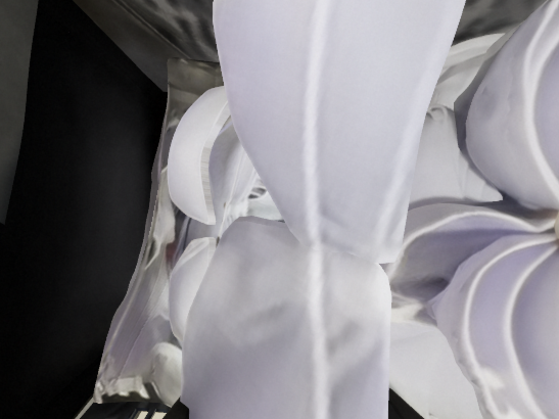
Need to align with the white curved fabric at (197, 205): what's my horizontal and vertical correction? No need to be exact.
left 6 cm, then up 0 cm

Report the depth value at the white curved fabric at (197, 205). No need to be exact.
24 cm

